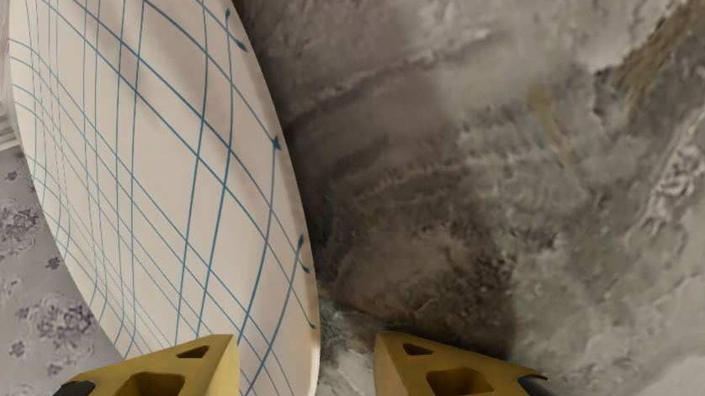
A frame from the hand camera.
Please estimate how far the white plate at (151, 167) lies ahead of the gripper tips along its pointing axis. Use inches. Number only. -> 2.1
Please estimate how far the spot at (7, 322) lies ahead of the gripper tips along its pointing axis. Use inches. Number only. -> 5.2
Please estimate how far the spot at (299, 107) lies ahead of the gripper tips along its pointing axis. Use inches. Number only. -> 0.6
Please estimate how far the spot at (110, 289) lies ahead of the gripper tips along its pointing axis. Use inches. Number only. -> 4.3
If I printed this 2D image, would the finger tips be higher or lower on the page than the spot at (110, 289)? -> lower
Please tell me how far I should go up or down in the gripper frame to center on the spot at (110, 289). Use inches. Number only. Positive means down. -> 2.9
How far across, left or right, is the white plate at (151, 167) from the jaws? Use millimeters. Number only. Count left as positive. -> 49
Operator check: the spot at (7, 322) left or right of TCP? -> left
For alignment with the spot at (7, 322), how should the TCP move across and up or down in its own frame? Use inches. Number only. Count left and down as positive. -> 9.5, 5.5
